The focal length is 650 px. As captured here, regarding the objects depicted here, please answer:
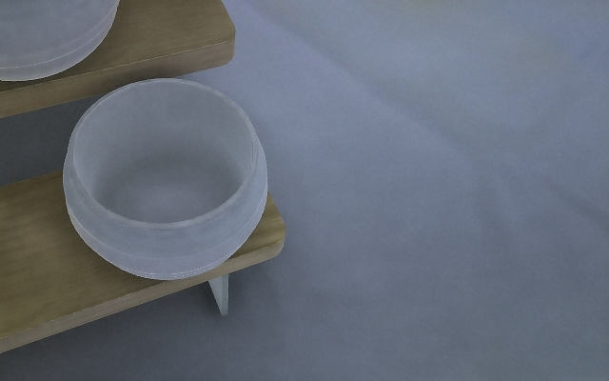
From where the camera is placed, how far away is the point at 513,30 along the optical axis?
371mm

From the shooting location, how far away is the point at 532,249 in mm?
294

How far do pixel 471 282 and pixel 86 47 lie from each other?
18.6 centimetres

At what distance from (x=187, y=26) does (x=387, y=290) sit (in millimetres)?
136

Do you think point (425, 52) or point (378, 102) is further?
point (425, 52)

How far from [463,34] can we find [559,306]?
0.535ft

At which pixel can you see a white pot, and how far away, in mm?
[173,212], 220 mm

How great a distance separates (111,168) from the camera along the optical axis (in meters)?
0.216

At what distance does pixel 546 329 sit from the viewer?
0.897ft

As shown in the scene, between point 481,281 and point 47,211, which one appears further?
point 481,281

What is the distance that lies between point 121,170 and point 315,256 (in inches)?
3.80

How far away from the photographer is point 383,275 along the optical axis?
279 millimetres

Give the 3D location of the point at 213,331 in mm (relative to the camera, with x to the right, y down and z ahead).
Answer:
(-36, 56, 258)

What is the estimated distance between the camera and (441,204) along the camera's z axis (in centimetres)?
30.2

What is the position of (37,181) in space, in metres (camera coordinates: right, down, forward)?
(-0.093, -0.003, 0.226)

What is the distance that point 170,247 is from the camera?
17.8 cm

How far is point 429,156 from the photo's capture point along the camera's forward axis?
0.316m

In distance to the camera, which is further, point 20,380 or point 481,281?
point 481,281
